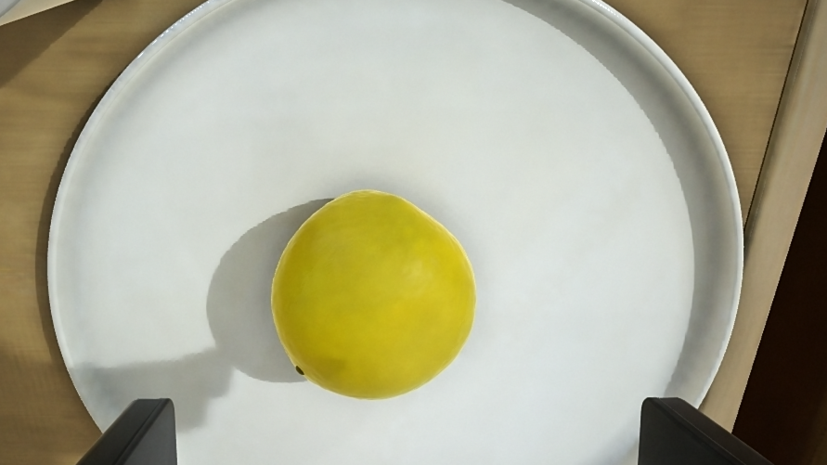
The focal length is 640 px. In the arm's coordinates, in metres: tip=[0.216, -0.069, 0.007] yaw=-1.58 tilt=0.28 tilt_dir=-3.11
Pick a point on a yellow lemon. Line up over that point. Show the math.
Yellow lemon: pixel (381, 268)
Where the gripper would land: (388, 271)
Error right in the picture ≈ -0.002 m
Error up in the picture ≈ 0.001 m
Picture right, in the arm's axes = (cos(yaw), sin(yaw)) = (cos(-1.58), sin(-1.58)) = (-0.009, -1.000)
Picture up, in the arm's axes = (-sin(yaw), cos(yaw)) = (1.000, -0.009)
Move = error right × picture right + error up × picture up = -0.002 × (-0.009, -1.000) + 0.001 × (1.000, -0.009) = (0.001, 0.002) m
New position = tip + move = (0.216, -0.069) + (0.001, 0.002) = (0.217, -0.067) m
Length of the move = √(0.001² + 0.002²) = 0.002 m
Lined up already (within 0.02 m)? 0.002 < 0.02, so yes
